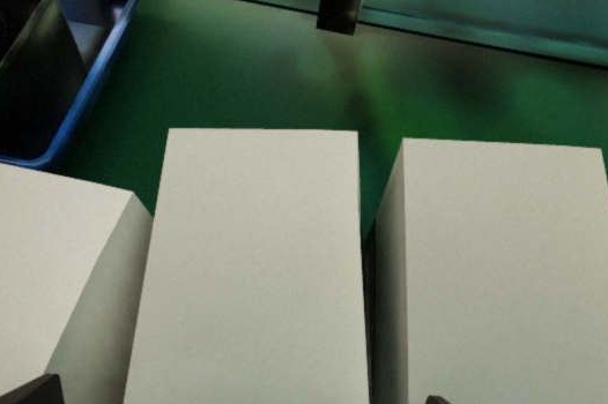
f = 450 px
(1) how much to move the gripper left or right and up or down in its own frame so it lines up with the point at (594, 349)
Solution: right: 11.9 cm, down: 1.7 cm
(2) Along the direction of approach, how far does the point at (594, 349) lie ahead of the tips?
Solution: 4.8 cm
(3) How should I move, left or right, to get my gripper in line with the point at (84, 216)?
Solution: left
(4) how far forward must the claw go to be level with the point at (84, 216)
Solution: 8.2 cm
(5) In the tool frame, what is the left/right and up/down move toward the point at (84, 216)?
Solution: left: 6.9 cm, up: 1.7 cm
